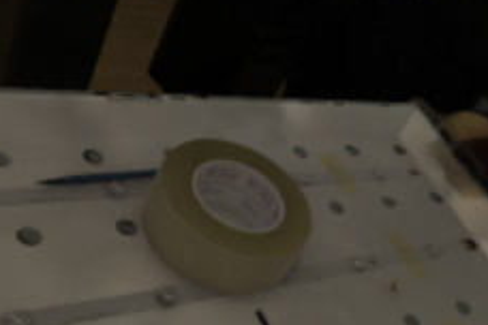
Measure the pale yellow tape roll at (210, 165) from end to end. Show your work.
Actual size ≈ 12.6 cm
Edges: (153, 181), (297, 253)
Size in the image = √((297 − 153)² + (253 − 181)²) = 161 px
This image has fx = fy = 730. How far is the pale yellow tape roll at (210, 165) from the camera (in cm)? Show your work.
Depth = focal length × actual size ÷ size in the image = 730 × 12.6 ÷ 161 = 57.1 cm
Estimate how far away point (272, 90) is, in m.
2.183
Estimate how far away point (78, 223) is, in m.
0.561
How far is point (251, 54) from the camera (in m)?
1.989
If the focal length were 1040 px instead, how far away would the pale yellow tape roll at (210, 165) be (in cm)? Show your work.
Depth = focal length × actual size ÷ size in the image = 1040 × 12.6 ÷ 161 = 81.4 cm
